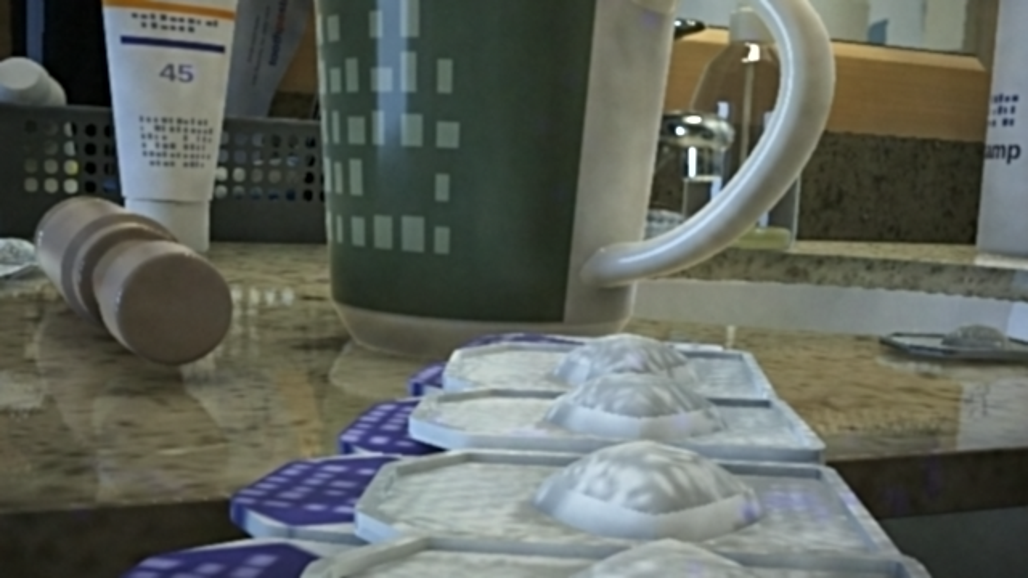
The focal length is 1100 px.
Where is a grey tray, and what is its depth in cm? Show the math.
Position in the image: (256, 225)
Opposite edges: (267, 243), (270, 117)
Apparent span = √((270 − 267)² + (243 − 117)²) = 126 px
True span ≈ 6.1 cm
Distance from the camera = focal length × true span ÷ apparent span = 1100 × 6.1 ÷ 126 = 53.3 cm
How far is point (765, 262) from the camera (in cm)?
67.8
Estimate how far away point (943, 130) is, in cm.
86.7
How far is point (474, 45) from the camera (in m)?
0.221
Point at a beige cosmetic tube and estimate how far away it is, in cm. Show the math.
Position in the image: (97, 254)
Opposite edges: (99, 329), (166, 228)
Apparent span = √((166 − 99)² + (329 − 228)²) = 121 px
True span ≈ 2.7 cm
Distance from the camera = focal length × true span ÷ apparent span = 1100 × 2.7 ÷ 121 = 24.5 cm
